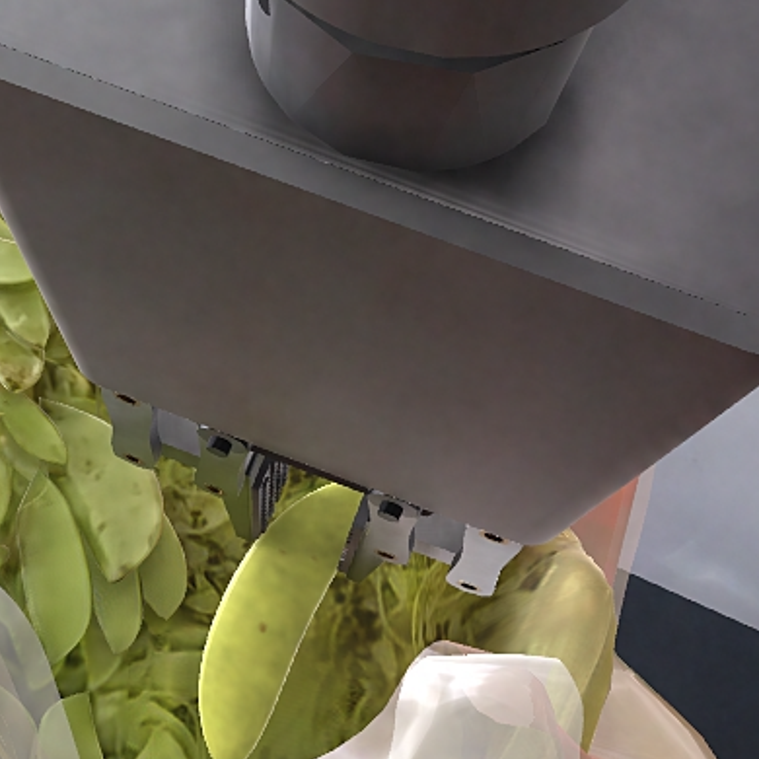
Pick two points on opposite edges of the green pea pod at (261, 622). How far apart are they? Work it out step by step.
Physical span ≈ 7.8 cm
Edges: (206, 745), (324, 486)
Span in the image = √((324 − 206)² + (745 − 486)²) = 285 px
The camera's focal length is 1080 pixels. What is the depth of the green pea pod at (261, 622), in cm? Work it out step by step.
Depth = focal length × physical span ÷ span in the image = 1080 × 7.8 ÷ 285 = 29.6 cm
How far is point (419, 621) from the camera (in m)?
0.410
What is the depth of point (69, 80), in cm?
10.7
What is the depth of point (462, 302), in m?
0.114
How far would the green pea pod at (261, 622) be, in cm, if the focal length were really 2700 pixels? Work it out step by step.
Depth = focal length × physical span ÷ span in the image = 2700 × 7.8 ÷ 285 = 73.9 cm
